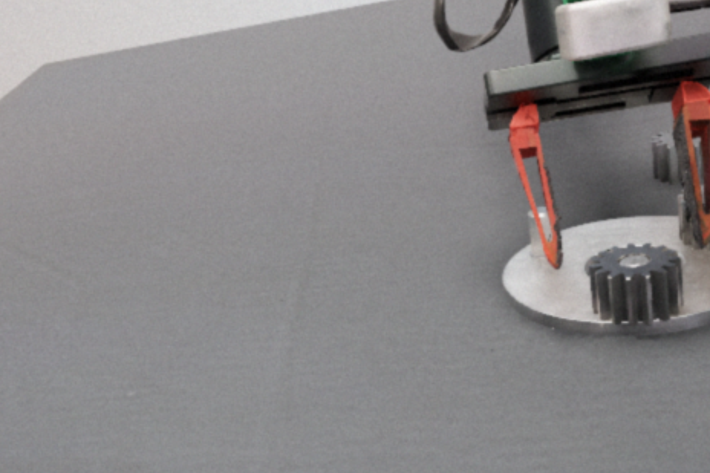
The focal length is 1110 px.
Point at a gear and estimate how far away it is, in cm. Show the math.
Position in the image: (651, 288)
Endpoints: (591, 284), (682, 284)
Size in the image = 682 - 591 = 91 px
True size: about 4.2 cm
Distance = focal length * true size / size in the image = 1110 * 4.2 / 91 = 51.2 cm
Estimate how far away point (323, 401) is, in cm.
53.7
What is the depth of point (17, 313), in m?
0.727
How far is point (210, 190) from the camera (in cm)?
89.2
